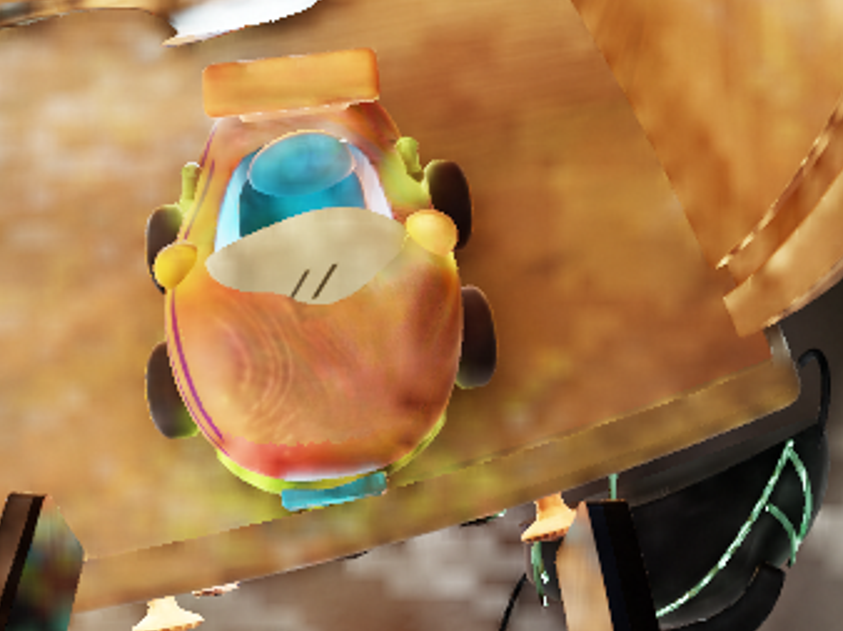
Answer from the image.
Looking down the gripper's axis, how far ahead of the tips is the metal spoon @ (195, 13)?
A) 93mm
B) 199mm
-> B) 199mm
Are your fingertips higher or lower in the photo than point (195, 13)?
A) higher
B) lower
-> B) lower
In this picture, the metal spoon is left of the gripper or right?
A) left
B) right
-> A) left
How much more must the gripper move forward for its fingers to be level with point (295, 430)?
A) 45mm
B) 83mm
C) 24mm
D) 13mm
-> C) 24mm
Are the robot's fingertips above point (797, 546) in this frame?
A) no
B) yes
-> B) yes
